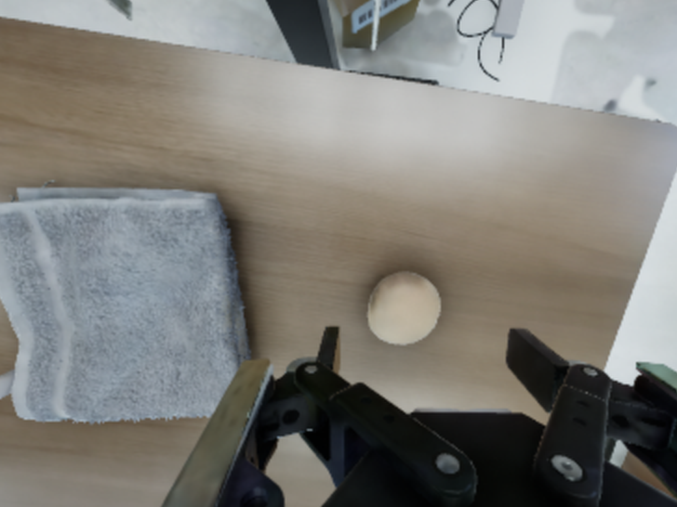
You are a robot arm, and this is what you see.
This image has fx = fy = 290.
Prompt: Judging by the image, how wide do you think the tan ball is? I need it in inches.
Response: 1.9 in

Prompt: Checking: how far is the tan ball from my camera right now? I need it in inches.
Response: 7.6 in

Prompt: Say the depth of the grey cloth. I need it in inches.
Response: 8.5 in

